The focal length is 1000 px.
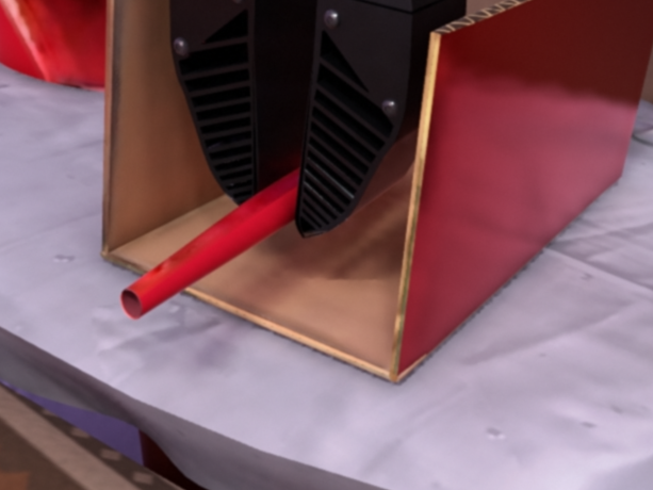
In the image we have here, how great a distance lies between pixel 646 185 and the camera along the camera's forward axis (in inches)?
13.34

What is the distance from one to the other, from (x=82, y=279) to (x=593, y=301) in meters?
0.14

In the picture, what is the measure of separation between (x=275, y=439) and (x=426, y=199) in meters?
0.06

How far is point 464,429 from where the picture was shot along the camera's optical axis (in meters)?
0.22

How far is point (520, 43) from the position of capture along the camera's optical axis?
22.3cm

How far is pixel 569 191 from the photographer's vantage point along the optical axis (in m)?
0.29

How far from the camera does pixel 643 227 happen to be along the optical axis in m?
0.31

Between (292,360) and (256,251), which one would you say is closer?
(292,360)

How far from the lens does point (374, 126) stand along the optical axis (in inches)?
8.53

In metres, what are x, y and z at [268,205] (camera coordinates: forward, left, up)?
(0.234, 0.013, 0.009)

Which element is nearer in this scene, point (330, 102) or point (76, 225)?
point (330, 102)

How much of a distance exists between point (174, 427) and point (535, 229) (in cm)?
11.5

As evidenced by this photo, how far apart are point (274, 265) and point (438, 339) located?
52mm

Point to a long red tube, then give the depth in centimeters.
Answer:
(258, 214), 23.0 centimeters

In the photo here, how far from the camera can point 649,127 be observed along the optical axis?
39.2 centimetres

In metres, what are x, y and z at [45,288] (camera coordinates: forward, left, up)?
(0.260, 0.071, -0.011)

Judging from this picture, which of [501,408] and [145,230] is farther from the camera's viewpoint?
[145,230]

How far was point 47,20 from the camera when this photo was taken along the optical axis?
0.37 metres
